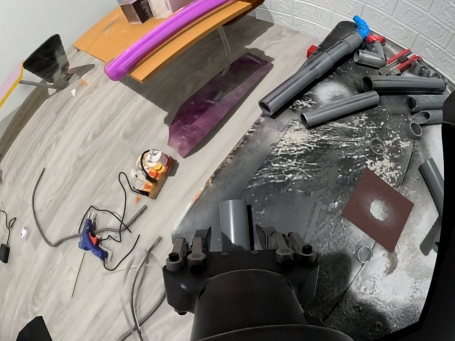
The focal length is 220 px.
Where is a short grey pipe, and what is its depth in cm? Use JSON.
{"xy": [237, 232], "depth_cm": 23.4}
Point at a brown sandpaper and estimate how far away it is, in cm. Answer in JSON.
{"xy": [360, 199], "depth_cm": 24.6}
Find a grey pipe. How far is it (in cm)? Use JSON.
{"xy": [287, 93], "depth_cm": 28.4}
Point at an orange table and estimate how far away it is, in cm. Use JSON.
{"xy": [183, 44], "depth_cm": 41.4}
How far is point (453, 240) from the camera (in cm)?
0.9
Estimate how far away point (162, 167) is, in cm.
55.0
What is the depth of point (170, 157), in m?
0.587
